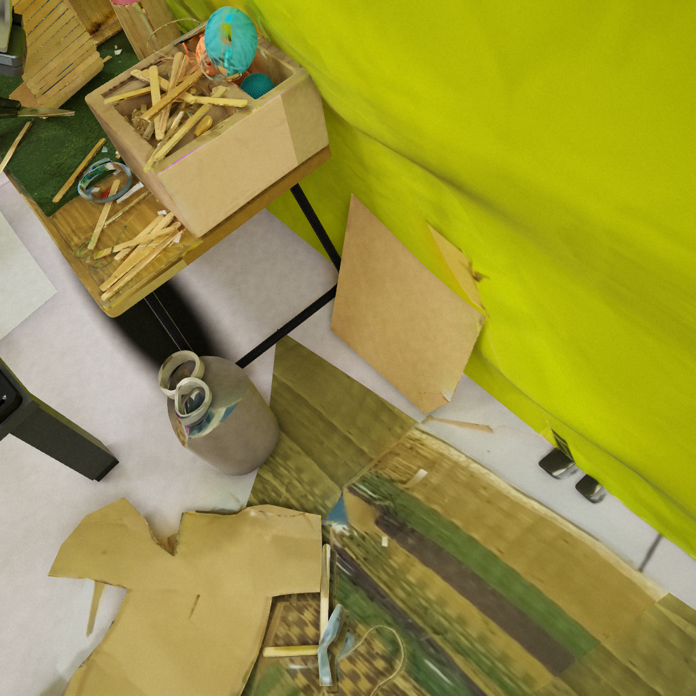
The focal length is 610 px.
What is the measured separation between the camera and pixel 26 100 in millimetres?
862

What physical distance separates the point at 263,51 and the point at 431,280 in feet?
1.04

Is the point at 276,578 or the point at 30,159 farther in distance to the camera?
the point at 30,159

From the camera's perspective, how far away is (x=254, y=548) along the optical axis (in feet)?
2.41

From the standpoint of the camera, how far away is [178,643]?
0.70 metres

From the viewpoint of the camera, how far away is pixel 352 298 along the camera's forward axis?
841mm

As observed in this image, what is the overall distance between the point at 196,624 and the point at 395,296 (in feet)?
1.51

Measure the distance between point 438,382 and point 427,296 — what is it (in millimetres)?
110

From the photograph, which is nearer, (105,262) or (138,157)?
(138,157)

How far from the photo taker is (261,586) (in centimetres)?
71.8

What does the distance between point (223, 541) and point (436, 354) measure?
1.156ft

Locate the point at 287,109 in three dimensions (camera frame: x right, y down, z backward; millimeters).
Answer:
(-63, -248, -631)

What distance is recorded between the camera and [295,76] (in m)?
0.62

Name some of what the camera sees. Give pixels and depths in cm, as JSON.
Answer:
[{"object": "cardboard sheet", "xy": [416, 350], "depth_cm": 77.5}, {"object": "large brown cardboard offcut", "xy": [207, 593], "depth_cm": 72.4}, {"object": "blue yarn ball", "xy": [234, 31], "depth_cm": 60.7}]

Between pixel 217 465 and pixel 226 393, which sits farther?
pixel 217 465

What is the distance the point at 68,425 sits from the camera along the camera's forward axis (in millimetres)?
767

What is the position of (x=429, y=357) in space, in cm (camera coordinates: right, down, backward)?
(10.3, 1.2, -76.1)

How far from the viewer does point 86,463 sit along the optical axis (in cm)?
81.2
